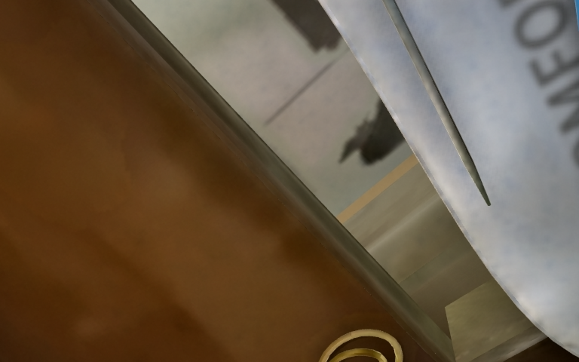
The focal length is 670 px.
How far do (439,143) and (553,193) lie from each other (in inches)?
0.88

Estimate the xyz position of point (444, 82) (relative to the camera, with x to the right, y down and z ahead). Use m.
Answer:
(0.026, -0.017, 0.113)

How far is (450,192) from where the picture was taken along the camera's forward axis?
121 millimetres

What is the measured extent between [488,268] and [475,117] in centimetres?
3.0

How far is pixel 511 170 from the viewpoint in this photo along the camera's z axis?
0.118 meters

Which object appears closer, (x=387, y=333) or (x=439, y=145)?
(x=439, y=145)

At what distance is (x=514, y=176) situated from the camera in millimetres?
118

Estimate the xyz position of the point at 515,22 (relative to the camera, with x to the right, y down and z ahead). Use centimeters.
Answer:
(3.6, -2.5, 10.7)

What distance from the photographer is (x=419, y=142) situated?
0.118m

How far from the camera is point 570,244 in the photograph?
0.400 feet

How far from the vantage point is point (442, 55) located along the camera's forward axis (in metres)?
0.111

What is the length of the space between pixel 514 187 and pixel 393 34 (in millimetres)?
35

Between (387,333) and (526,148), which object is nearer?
(526,148)

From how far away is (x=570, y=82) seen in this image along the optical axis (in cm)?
11.0

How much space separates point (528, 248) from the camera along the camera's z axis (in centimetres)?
12.3
